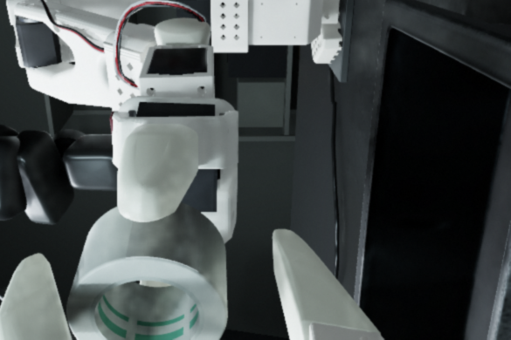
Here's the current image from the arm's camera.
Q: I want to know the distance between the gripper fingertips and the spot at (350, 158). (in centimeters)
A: 29.5 centimetres
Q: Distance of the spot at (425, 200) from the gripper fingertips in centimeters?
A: 9.0 centimetres
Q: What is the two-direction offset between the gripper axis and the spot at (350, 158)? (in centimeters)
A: Right 10.0 centimetres, down 11.7 centimetres
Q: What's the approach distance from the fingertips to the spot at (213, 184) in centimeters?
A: 4.8 centimetres
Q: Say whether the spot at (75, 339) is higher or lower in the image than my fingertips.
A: Lower
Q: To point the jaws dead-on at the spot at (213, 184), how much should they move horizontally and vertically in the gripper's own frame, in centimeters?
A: Left 0.3 centimetres, down 1.2 centimetres
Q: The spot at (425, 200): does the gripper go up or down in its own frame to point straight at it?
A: Down
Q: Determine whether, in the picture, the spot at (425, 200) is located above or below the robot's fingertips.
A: Above
